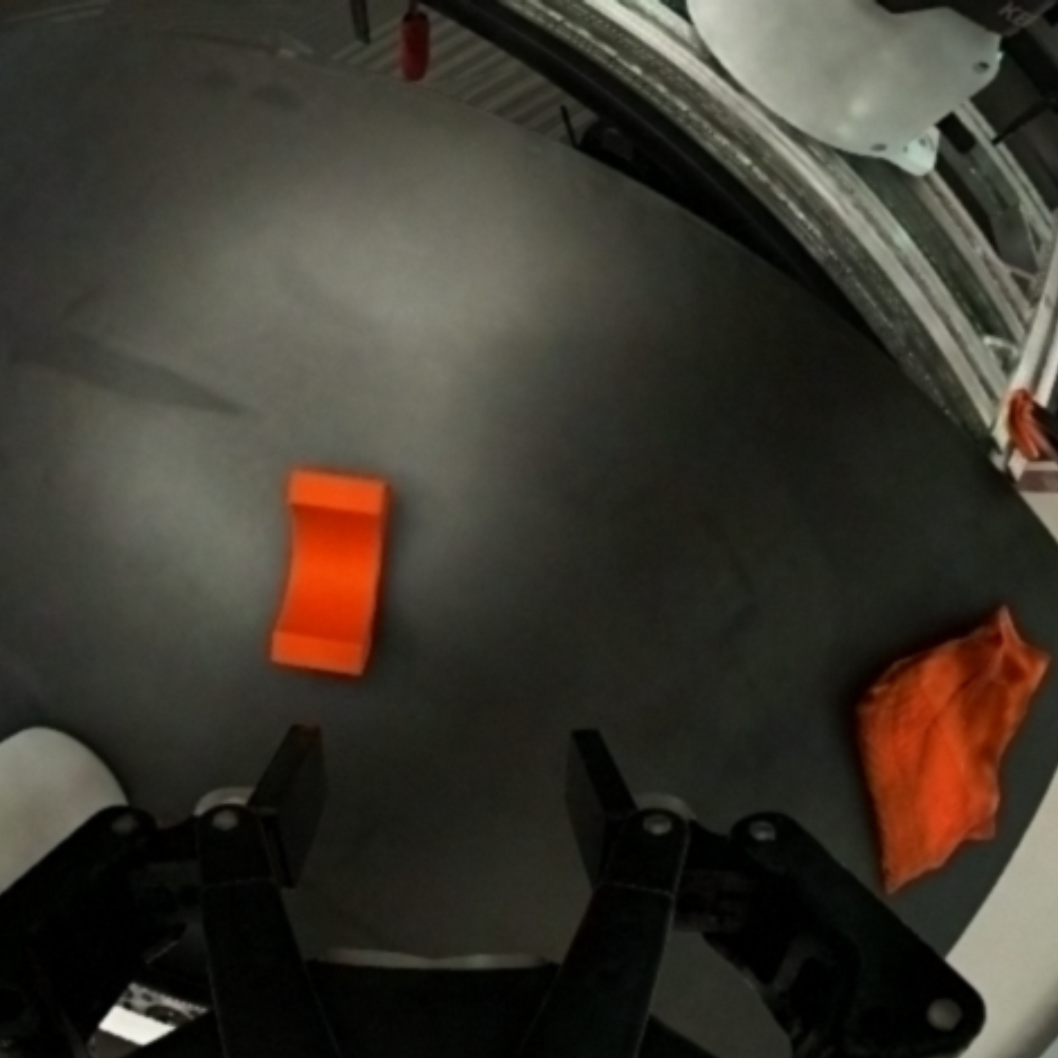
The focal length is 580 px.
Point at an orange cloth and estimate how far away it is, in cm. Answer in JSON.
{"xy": [982, 696], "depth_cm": 21.2}
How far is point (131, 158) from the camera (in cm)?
18.5
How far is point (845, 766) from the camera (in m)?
0.23
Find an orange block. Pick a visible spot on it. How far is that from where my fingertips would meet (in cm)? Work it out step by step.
Where the fingertips would meet: at (445, 753), depth ~ 13.8 cm
Orange block: at (323, 507), depth ~ 17.2 cm
Ahead = object depth - fingertip depth = 17.2 - 13.8 = 3.4 cm
Right of the fingertips ~ -3.8 cm
Down from the fingertips ~ -6.3 cm
Total distance = sqrt(ahead**2 + right**2 + down**2) = sqrt(3.4**2 + (-3.8)**2 + (-6.3)**2) = 8.1 cm
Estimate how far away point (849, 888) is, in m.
0.06
